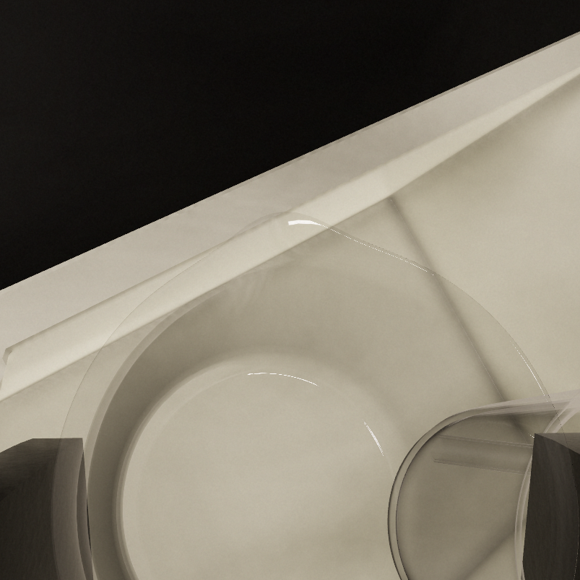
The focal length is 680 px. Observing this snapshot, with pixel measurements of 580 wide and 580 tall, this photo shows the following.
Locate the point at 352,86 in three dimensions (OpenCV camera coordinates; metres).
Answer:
(0.027, -0.088, 0.294)

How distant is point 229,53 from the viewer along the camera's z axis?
271 millimetres

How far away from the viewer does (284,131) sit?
0.273m

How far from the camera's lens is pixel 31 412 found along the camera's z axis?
205 mm

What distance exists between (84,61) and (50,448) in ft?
0.666

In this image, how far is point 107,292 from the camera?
0.110m

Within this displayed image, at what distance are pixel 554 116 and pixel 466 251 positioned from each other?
6.7 centimetres

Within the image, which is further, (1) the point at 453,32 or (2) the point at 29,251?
(1) the point at 453,32

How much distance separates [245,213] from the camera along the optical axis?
12.5 cm

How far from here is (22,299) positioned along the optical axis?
10.5 centimetres

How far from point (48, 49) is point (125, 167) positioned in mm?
49

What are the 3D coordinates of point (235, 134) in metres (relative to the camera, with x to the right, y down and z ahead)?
(-0.021, -0.060, 0.263)

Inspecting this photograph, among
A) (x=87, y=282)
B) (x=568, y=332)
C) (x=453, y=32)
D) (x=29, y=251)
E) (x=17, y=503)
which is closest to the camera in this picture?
(x=17, y=503)

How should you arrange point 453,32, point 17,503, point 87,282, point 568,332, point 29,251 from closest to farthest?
point 17,503
point 87,282
point 29,251
point 568,332
point 453,32

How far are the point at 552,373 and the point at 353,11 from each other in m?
0.177

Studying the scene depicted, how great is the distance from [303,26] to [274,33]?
15 mm

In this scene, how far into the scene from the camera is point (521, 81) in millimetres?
166

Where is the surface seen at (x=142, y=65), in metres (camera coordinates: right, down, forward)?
(-0.055, -0.084, 0.253)

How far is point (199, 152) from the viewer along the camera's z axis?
25.5 centimetres

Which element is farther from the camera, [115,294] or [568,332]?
[568,332]

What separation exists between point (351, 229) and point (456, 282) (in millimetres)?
48

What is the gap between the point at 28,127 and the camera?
229 millimetres

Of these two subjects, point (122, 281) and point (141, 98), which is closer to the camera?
point (122, 281)
